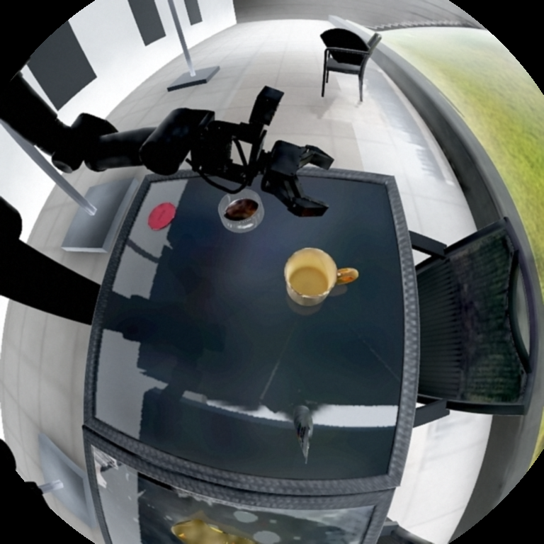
<question>Say the depth of the small round dish at <231, 209>. (in inches)</question>
<answer>Around 20.8 inches.</answer>
<question>Which sits closer to the camera, the cream mug at <312, 271> or the spot at <212, 116>, in this frame?</question>
<answer>The spot at <212, 116>.</answer>
<question>How much more distant from the viewpoint is the round red coaster at <160, 216> than the spot at <288, 194>, in inches?</question>
<answer>Around 10.1 inches.</answer>
<question>Identify the one closer to the camera: the spot at <161, 224> or the spot at <419, 292>.</question>
<answer>The spot at <161, 224>.</answer>
<question>Depth to the spot at <74, 350>, please. (in inches)</question>
<answer>Around 45.1 inches.</answer>
